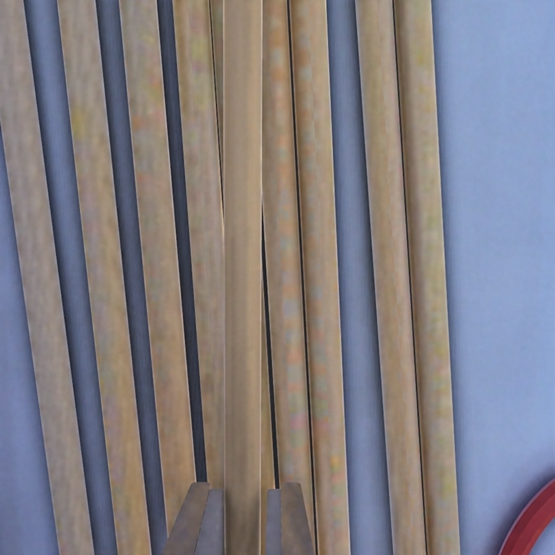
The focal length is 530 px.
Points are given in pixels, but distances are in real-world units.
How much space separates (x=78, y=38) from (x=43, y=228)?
0.165 ft

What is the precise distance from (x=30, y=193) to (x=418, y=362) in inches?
4.54

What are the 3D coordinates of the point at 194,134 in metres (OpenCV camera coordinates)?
(-0.022, -0.037, 0.138)

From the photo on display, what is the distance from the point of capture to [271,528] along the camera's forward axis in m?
0.103

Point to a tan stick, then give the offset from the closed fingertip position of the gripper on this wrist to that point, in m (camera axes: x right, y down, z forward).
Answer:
[407, 475], offset (0.044, 0.001, 0.031)

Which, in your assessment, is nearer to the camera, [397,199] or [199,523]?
[199,523]

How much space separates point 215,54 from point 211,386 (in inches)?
3.50

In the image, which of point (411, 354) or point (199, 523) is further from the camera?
point (411, 354)

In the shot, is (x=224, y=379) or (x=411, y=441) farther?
(x=411, y=441)

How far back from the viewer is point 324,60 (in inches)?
5.40

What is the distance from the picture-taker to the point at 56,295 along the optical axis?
0.146 m

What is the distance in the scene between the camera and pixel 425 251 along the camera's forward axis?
142mm

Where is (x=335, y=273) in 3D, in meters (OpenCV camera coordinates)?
(0.016, -0.001, 0.145)

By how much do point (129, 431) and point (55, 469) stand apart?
0.023m

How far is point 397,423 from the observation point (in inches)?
5.83

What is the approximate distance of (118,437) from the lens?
0.149 metres

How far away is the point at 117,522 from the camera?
6.02 inches

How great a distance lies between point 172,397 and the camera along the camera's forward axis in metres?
0.147
